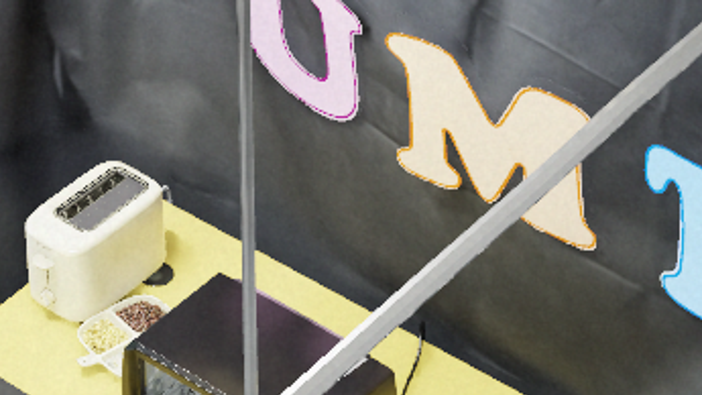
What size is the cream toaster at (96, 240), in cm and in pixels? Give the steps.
Physical size ≈ 26.9 cm
Opposite edges: (30, 290), (162, 191)
Size in pixels = sqrt((162 - 30)^2 + (290 - 191)^2) = 165 px
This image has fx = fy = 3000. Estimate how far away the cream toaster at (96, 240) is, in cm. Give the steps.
Depth = focal length * physical size / size in pixels = 3000 * 26.9 / 165 = 489.1 cm
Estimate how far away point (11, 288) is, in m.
5.416
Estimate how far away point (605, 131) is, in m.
2.557
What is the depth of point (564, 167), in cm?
252.2
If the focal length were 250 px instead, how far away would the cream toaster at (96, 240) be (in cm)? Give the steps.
Depth = focal length * physical size / size in pixels = 250 * 26.9 / 165 = 40.8 cm
